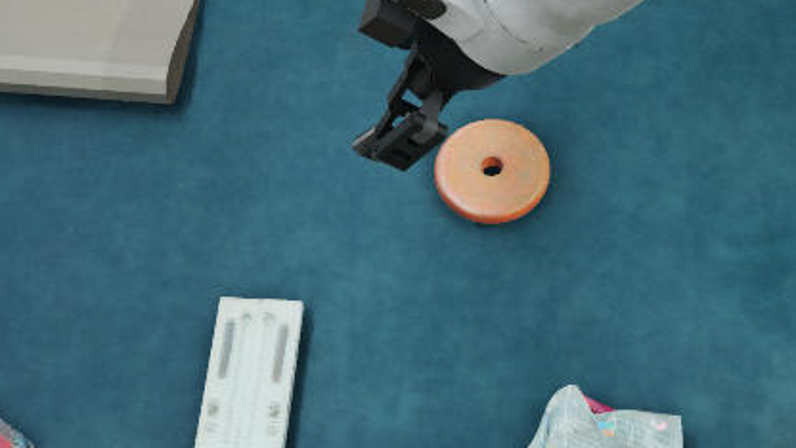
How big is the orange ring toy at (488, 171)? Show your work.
Actual size ≈ 8.7 cm
Edges: (434, 171), (548, 171)
Size in the image = 548 − 434 = 114 px
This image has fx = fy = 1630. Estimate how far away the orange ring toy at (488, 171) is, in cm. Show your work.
Distance = focal length × actual size / size in the image = 1630 × 8.7 / 114 = 124.4 cm
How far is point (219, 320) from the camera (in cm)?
118.4
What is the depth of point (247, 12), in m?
1.334
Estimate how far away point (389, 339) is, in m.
1.194
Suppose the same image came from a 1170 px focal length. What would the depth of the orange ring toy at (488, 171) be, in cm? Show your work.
Distance = focal length × actual size / size in the image = 1170 × 8.7 / 114 = 89.3 cm
